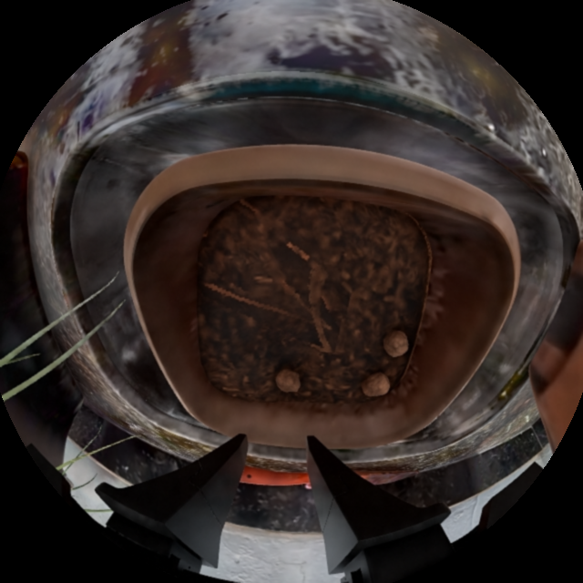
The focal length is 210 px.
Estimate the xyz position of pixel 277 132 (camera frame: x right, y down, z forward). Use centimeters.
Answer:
(-0.9, -10.7, 11.5)

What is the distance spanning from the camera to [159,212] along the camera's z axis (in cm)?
6.4

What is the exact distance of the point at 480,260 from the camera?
0.081 meters

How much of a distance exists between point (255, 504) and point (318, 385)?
0.231 metres

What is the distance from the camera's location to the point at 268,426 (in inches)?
6.12

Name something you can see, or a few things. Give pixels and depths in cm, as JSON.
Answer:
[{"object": "brown soil tub", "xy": [347, 255], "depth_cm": 14.0}, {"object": "soil clod", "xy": [286, 381], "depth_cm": 15.8}]

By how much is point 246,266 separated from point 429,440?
30.0 cm

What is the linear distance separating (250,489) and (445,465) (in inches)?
13.53

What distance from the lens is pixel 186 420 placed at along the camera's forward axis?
20.6 cm

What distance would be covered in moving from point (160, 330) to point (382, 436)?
18.5cm

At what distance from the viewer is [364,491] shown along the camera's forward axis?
1.63 inches

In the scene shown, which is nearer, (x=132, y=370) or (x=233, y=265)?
(x=233, y=265)

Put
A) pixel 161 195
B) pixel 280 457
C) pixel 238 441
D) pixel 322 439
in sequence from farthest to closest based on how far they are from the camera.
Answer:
1. pixel 280 457
2. pixel 322 439
3. pixel 238 441
4. pixel 161 195

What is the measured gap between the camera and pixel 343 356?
16.4 centimetres

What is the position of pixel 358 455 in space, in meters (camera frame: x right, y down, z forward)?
(0.077, 0.188, 0.185)

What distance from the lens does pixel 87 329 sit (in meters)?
0.137

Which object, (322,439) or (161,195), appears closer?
(161,195)

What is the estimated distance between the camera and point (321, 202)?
12.4 centimetres
